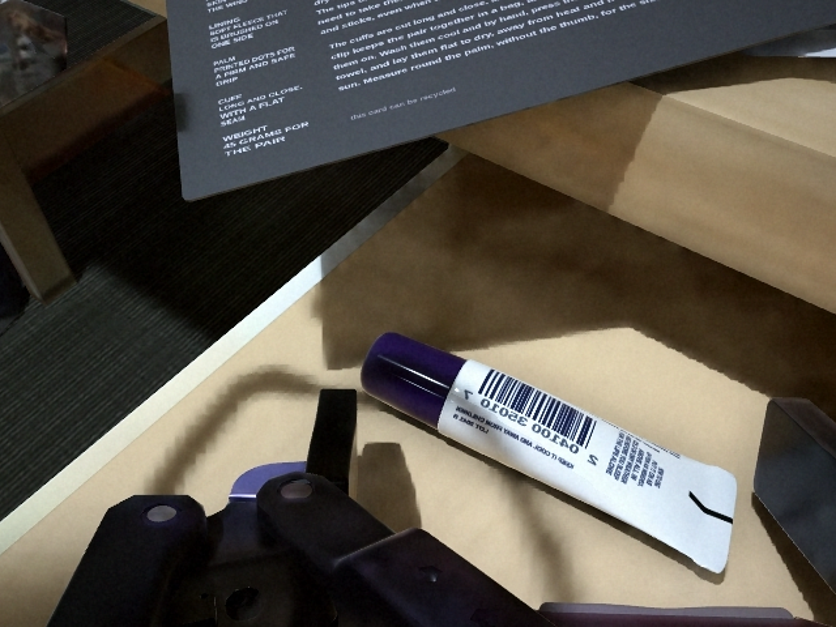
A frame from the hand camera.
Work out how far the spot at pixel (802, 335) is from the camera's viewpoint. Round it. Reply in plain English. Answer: The camera sees the spot at pixel (802, 335) at a depth of 0.19 m.
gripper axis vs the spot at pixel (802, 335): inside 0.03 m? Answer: no
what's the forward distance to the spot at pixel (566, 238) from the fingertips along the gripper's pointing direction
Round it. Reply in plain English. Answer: For the fingertips to be even with the spot at pixel (566, 238), the arm must advance 0.06 m.
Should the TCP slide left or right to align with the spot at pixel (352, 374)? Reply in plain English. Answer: Measured against the claw, the spot at pixel (352, 374) lies left.
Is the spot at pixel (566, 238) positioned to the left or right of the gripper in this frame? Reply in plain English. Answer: Horizontally, the spot at pixel (566, 238) is offset from the gripper to the right.
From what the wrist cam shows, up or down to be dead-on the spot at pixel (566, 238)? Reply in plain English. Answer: In the camera picture, the vertical way to aim at the spot at pixel (566, 238) is up.
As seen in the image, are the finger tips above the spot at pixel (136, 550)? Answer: Yes.
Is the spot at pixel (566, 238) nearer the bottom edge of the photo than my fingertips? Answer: No.
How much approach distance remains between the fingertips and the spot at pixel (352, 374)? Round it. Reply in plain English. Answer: Along the tool axis, the spot at pixel (352, 374) sits beyond the tool tip by 0.02 m.
